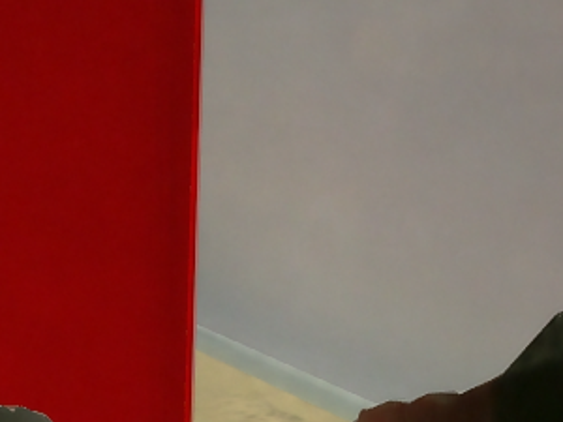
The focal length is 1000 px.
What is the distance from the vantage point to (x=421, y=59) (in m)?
0.518

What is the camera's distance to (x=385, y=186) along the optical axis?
0.557m

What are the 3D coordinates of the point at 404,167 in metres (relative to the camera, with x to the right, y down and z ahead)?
(0.067, -0.023, 0.545)

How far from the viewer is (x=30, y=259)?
0.197 metres

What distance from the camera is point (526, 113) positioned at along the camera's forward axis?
49.0cm

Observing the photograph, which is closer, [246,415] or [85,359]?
[85,359]

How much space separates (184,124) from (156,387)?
0.172 ft

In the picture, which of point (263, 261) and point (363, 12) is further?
point (263, 261)

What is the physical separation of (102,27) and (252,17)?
39.7 cm

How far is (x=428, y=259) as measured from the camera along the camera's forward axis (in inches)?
21.77

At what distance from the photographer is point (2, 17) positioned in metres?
0.193

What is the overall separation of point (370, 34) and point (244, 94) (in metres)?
0.102

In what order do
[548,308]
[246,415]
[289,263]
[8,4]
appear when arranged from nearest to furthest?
[8,4]
[548,308]
[246,415]
[289,263]

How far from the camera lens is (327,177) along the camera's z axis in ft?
1.907

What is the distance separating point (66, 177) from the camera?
19.6cm

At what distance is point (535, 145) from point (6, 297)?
348mm

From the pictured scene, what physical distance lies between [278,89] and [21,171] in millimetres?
398

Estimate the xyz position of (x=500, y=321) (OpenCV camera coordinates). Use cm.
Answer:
(11.5, 5.8, 53.5)

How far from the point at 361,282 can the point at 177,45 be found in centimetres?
40.7

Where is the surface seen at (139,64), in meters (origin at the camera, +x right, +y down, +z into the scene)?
(-0.028, -0.029, 0.194)

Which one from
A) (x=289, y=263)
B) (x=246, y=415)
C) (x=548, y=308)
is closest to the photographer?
(x=548, y=308)

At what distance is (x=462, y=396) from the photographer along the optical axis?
63 millimetres

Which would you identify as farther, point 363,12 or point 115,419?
point 363,12
